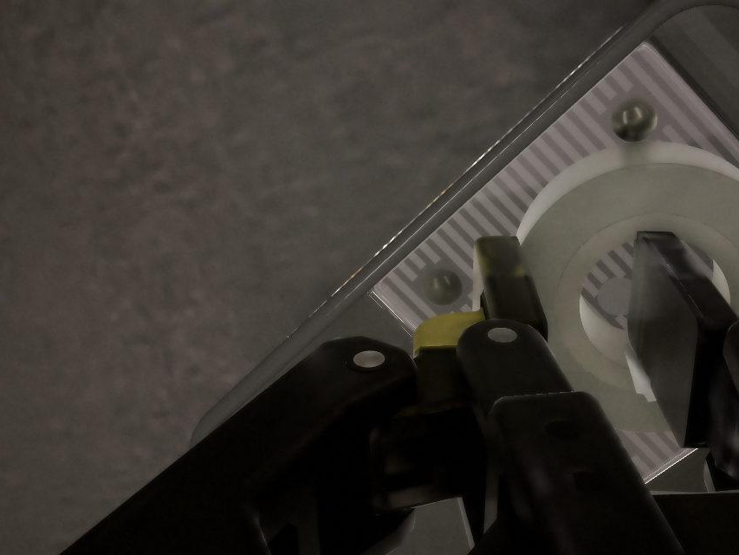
how far away is the surface at (409,453) from the camera in this shot
A) 122mm
B) 82mm
A)

Where along the depth axis is the surface at (236,5), counting from the camera?
A) 115mm
B) 191mm
B)

The surface at (12,64) vs the surface at (555,380): is the first one nearer the camera?
A) Yes
B) No
B)

In this photo, does the surface at (460,390) lie less than 70mm from the point the shot was taken from?
A) Yes
B) No
B)

Let me know the depth of the surface at (273,462).
A) 209mm
B) 101mm
C) 49mm
D) 431mm
B)

How far off is the surface at (273,462) from the surface at (12,64)?
A) 1286mm
B) 290mm
C) 611mm
D) 138mm
D)

camera to the surface at (570,419) distance pls
A) 70mm
B) 99mm
B)

I need the actual distance from the surface at (555,380) to the surface at (409,453), not the on-screen one.
22mm.

